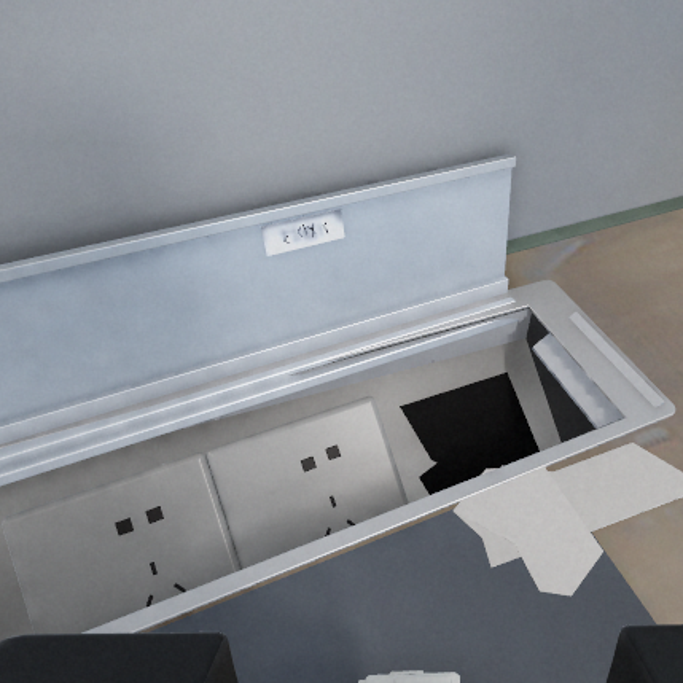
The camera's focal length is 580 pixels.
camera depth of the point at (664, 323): 0.29 m
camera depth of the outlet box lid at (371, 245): 0.27 m
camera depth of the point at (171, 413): 0.27 m
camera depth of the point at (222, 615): 0.20 m
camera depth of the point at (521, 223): 0.31 m
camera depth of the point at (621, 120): 0.29 m
